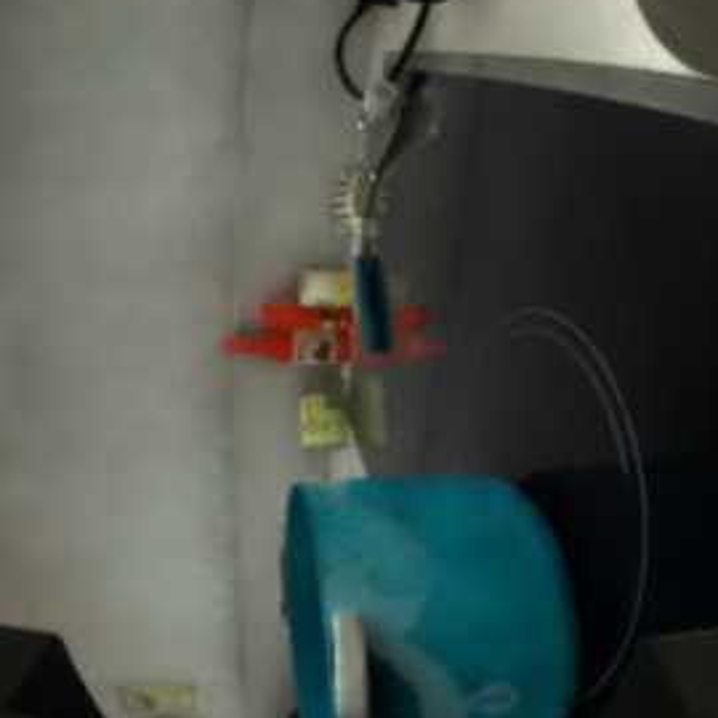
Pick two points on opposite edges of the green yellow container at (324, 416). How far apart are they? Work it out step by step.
Actual size ~ 6.4 cm
Endpoints: (324, 377), (324, 451)
Size in pixels = 451 - 377 = 74 px
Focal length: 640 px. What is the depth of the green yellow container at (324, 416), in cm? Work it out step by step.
Distance from the camera = focal length * actual size / size in pixels = 640 * 6.4 / 74 = 55.4 cm
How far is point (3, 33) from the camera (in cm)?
38.0
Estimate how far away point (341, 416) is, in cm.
55.1
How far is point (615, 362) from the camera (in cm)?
16.9
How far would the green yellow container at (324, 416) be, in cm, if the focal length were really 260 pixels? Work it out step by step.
Distance from the camera = focal length * actual size / size in pixels = 260 * 6.4 / 74 = 22.5 cm
